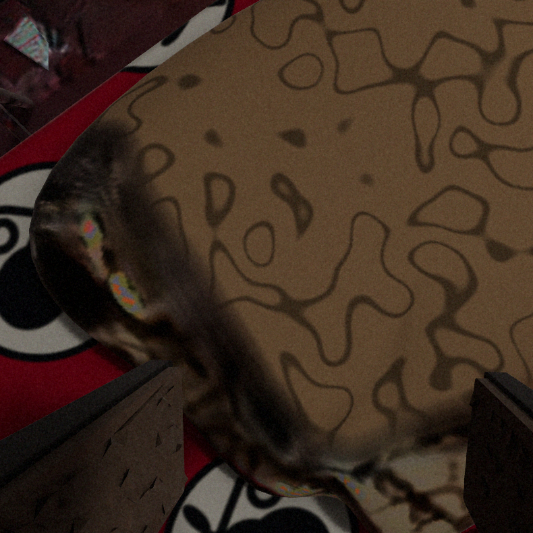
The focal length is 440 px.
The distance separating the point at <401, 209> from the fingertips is 18.4 centimeters.
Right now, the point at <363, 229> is 17.4 centimeters from the gripper tips.
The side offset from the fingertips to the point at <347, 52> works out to 0.7 centimeters to the right.
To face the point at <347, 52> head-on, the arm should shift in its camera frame up.
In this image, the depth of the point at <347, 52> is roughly 24.9 centimeters.
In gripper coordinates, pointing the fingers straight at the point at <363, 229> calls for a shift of 1.6 centimeters to the right and 4.3 centimeters up.
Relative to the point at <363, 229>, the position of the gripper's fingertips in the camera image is lower.
